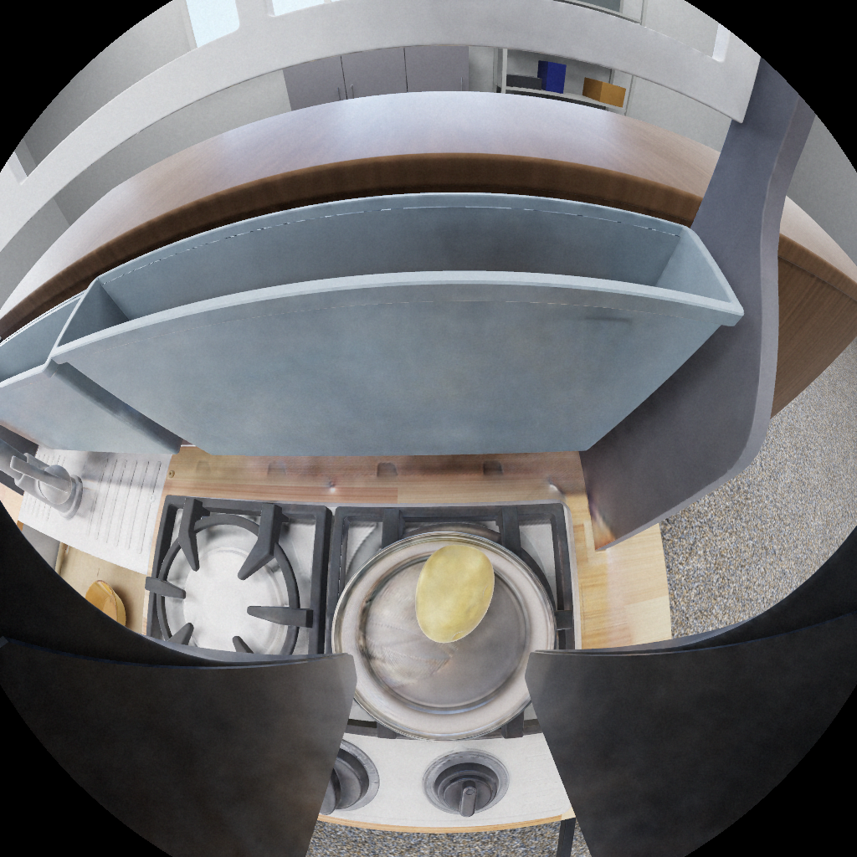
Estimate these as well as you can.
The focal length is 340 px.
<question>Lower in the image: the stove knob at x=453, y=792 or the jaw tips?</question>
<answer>In the image, the stove knob at x=453, y=792 appears lower than the jaw tips.</answer>
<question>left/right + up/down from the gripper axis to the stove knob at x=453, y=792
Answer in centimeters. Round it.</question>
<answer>It's 1 centimeter to the right and 13 centimeters down in the gripper's frame.</answer>
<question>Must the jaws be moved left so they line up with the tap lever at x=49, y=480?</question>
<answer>Yes.</answer>
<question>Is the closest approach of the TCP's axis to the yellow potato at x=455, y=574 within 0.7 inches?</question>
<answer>Yes.</answer>
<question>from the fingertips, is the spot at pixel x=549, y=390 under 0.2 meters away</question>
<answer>Yes.</answer>
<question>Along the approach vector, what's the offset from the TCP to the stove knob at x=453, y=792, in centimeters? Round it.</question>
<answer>About 1 centimeter.</answer>
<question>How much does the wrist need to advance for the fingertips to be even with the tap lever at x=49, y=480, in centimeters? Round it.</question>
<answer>Approximately 9 centimeters.</answer>
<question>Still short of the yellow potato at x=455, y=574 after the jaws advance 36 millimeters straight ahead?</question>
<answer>Yes.</answer>
